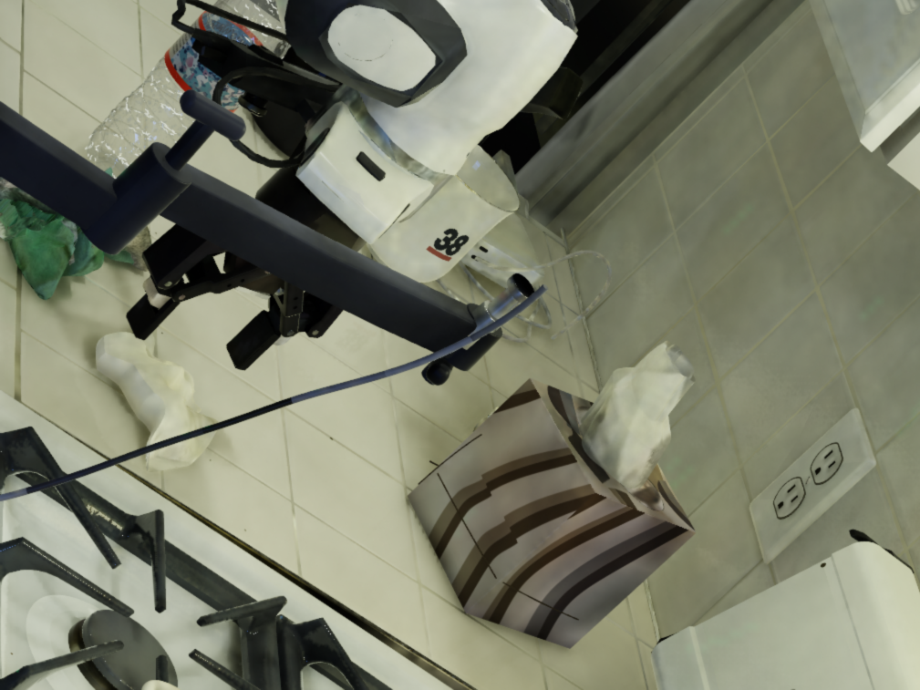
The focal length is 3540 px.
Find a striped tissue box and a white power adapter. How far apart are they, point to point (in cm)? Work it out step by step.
Striped tissue box: at (532, 573), depth ≈ 237.9 cm
White power adapter: at (496, 261), depth ≈ 281.1 cm
Gap in the image plane ≈ 22.1 cm
Depth gap = 281.1 - 237.9 = 43.2 cm
Straight-line distance = √(gap in the image plane² + depth gap²) = √(22.1² + 43.2²) = 48.5 cm
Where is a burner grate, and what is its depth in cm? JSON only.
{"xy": [226, 596], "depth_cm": 217.4}
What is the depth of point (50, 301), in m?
2.27
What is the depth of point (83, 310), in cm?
229.6
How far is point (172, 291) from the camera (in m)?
2.20
